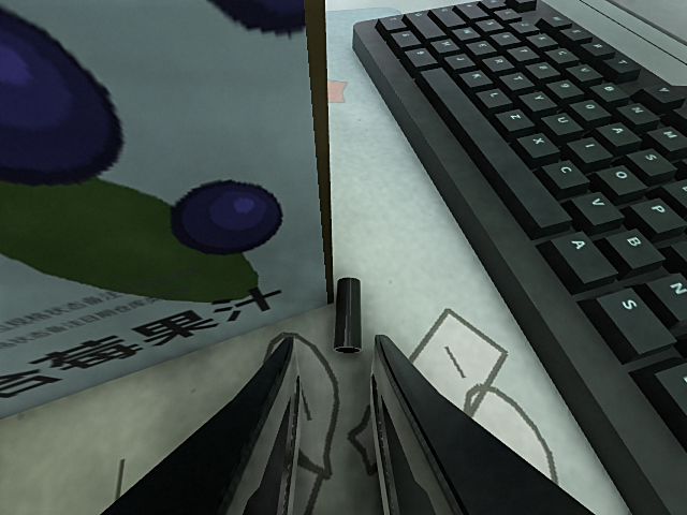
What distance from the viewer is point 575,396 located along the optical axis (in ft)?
0.293

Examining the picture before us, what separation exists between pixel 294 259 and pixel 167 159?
3.9 centimetres

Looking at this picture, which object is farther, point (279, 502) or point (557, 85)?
point (557, 85)

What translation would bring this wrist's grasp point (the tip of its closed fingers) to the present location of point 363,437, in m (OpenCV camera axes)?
(0.009, 0.024, -0.006)

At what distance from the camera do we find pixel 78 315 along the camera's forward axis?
2.41 inches

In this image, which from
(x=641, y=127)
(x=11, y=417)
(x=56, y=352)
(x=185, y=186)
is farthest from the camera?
(x=641, y=127)

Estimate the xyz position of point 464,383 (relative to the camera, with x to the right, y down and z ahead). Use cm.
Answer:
(4.1, 4.3, 9.7)

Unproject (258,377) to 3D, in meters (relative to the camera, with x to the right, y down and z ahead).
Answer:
(-0.021, 0.029, 0.068)

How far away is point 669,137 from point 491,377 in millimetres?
138

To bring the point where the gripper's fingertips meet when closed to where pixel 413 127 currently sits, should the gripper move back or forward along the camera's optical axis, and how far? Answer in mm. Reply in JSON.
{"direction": "forward", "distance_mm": 55}

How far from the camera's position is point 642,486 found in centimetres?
7.5

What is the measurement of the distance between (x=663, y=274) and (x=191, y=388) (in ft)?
0.556

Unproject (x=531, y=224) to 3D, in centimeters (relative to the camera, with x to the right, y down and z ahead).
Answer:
(7.3, -1.3, 11.0)

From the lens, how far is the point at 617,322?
0.290 ft

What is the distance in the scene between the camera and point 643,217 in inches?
4.22

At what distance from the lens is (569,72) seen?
0.156m

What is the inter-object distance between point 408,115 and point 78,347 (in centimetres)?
16.3

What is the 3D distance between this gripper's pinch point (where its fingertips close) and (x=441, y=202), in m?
0.089

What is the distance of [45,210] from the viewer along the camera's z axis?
0.131 feet

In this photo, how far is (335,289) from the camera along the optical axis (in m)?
0.114

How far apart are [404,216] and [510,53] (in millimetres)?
127

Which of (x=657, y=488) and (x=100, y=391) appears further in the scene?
(x=100, y=391)

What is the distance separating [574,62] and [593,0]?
209 mm

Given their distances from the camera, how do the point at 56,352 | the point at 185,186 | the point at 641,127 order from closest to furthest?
the point at 185,186
the point at 56,352
the point at 641,127

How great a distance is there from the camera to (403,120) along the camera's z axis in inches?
6.31

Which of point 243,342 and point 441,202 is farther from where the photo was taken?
point 441,202

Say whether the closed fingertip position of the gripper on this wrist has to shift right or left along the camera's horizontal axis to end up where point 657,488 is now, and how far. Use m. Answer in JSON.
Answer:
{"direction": "right", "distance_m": 0.084}
